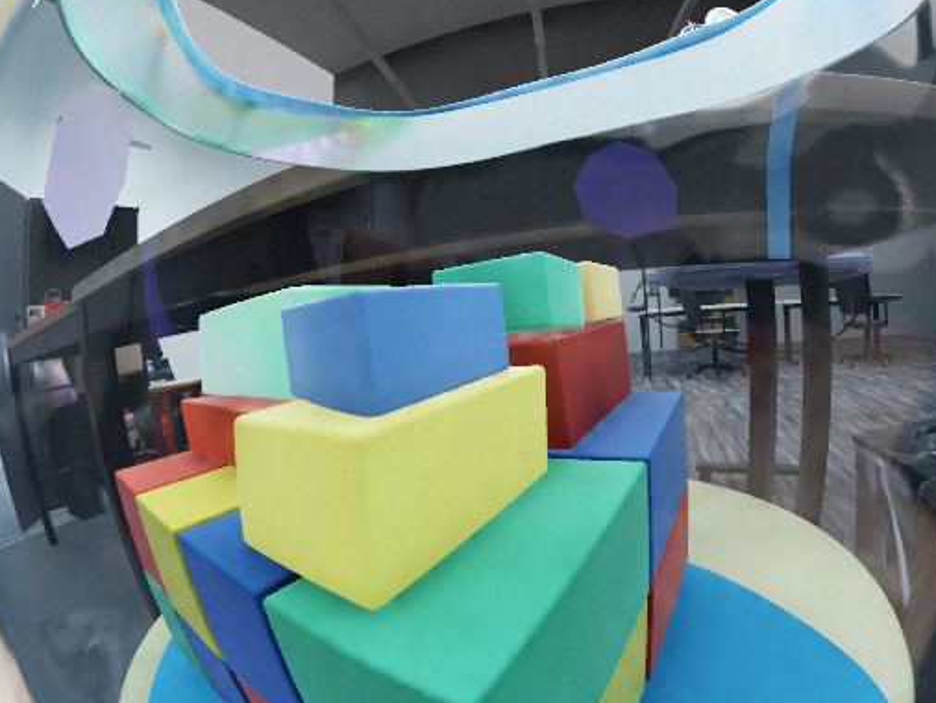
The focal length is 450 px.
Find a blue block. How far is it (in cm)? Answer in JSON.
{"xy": [350, 357], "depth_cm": 6.0}
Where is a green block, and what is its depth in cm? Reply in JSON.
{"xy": [531, 589], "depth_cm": 5.3}
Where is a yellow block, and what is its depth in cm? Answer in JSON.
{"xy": [319, 496], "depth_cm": 5.5}
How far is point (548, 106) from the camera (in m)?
0.226
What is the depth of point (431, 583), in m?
0.056
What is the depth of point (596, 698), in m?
0.063
